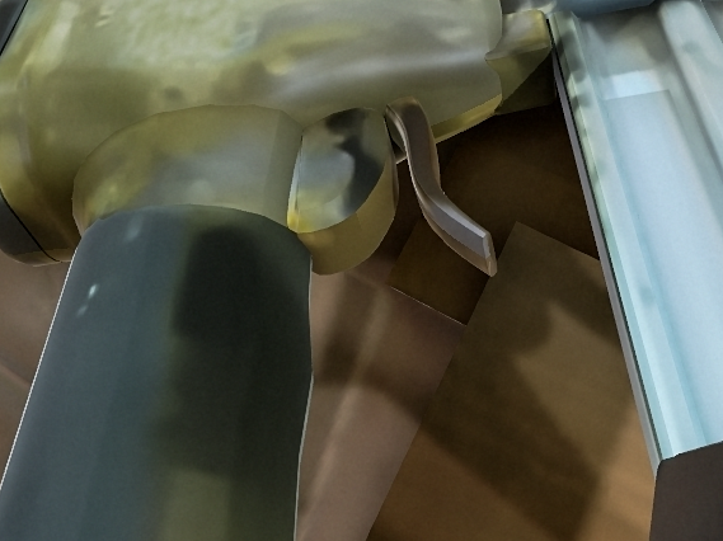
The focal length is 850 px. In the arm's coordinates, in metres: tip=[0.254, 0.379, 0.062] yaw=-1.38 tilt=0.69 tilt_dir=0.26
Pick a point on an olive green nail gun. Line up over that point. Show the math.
Olive green nail gun: pixel (229, 137)
Where the gripper would land: (394, 494)
Gap right in the picture ≈ -0.029 m
Gap up in the picture ≈ 0.065 m
Picture right, in the arm's axes = (cos(yaw), sin(yaw)) = (cos(-1.38), sin(-1.38)) = (0.190, -0.982)
Picture up, in the arm's axes = (-sin(yaw), cos(yaw)) = (0.982, 0.190)
Move = gap right * picture right + gap up * picture up = -0.029 * (0.190, -0.982) + 0.065 * (0.982, 0.190) = (0.058, 0.041) m
Target = tip + move = (0.254, 0.379) + (0.058, 0.041) = (0.312, 0.420) m
Distance to move = sqrt(0.058^2 + 0.041^2) = 0.071 m
Lined up to begin with (within 0.02 m)? 0.071 >= 0.02, so no
